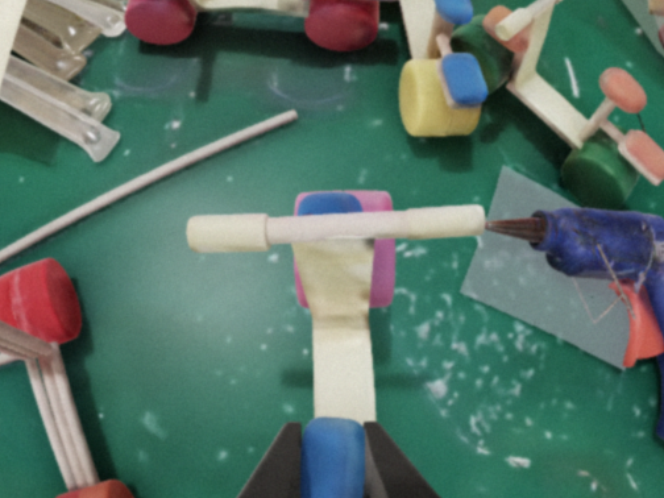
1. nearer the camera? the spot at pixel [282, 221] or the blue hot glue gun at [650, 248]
The spot at pixel [282, 221]
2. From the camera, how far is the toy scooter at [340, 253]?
4 in
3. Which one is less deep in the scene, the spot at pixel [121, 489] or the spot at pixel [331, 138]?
The spot at pixel [121, 489]
